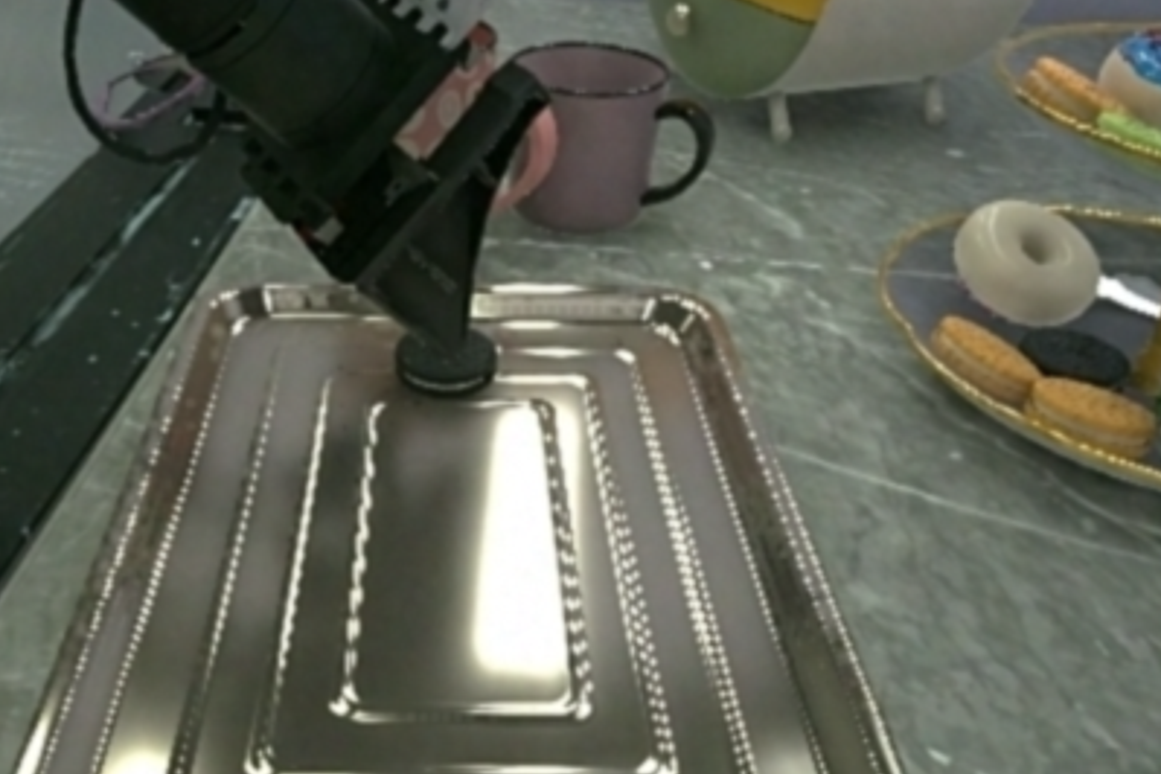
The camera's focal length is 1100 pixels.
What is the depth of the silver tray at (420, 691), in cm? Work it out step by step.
Real span ≈ 25.2 cm
Edge pixels: (65, 631), (854, 643)
Span in the image = √((854 − 65)² + (643 − 631)²) = 789 px
Depth = focal length × real span / span in the image = 1100 × 25.2 / 789 = 35.1 cm
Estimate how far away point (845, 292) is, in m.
0.576
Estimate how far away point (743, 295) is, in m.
0.571
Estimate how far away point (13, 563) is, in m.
0.408
